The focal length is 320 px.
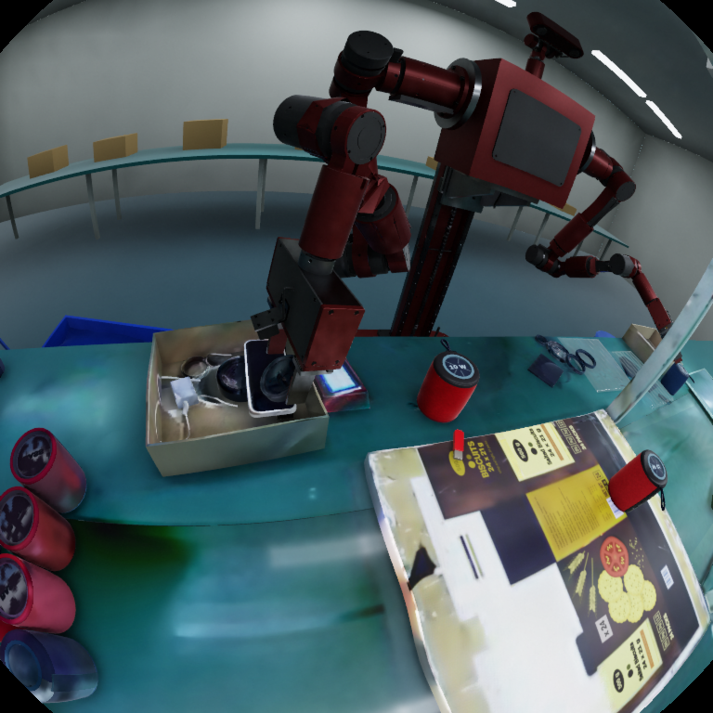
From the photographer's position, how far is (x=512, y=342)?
27.49 inches

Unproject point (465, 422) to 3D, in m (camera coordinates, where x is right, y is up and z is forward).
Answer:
(0.176, -0.107, 0.492)

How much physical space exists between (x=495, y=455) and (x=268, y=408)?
1.061ft

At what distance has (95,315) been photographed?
5.129 feet

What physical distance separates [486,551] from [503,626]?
9.7 cm

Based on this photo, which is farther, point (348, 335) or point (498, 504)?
point (498, 504)

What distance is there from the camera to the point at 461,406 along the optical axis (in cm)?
46.1

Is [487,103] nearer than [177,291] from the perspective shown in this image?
Yes

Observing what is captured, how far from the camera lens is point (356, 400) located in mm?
461

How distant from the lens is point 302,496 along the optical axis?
0.361 m

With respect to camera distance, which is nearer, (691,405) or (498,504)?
(498,504)

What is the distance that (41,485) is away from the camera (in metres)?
0.207

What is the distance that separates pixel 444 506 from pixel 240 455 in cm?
25.3

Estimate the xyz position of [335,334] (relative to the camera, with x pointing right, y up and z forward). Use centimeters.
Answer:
(-1.9, 2.0, 29.3)

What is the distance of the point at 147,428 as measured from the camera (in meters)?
0.306

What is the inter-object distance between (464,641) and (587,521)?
26.4 centimetres

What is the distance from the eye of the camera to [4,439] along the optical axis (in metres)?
0.275
